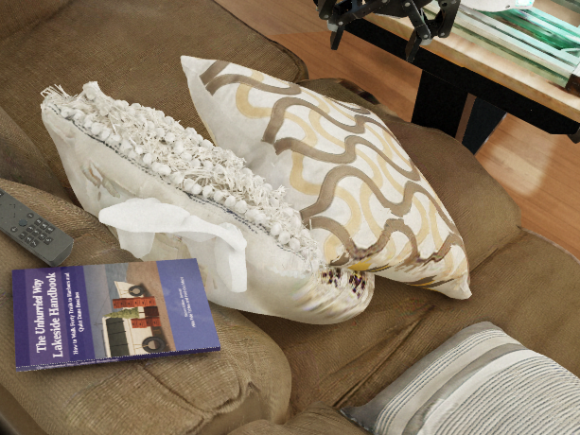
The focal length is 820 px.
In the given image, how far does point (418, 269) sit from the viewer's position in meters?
1.343

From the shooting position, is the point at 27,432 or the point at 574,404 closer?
the point at 27,432

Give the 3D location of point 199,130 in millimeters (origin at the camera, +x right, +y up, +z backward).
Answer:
(-182, 176, -1641)

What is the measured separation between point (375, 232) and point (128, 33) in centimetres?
85.6

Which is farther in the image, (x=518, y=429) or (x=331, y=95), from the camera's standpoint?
(x=331, y=95)

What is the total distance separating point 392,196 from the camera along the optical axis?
126.7cm

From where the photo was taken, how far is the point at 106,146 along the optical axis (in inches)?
45.39

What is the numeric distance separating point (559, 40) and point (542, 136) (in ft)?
2.984

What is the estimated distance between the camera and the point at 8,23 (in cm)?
176.1

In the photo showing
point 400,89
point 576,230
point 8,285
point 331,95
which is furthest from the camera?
point 400,89

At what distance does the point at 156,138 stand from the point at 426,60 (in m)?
0.592

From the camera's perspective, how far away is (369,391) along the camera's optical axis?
4.539 ft

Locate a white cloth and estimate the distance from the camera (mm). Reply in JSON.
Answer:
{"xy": [124, 217], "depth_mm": 1036}

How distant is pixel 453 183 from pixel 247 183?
0.556m

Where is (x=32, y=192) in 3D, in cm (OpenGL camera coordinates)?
(-35.6, 3.5, -113.4)

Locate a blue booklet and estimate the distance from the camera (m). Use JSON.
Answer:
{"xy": [94, 321], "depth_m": 0.965}

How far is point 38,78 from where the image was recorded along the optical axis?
5.534ft

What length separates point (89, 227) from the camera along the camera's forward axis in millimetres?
1130

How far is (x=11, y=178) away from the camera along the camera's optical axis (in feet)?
4.124
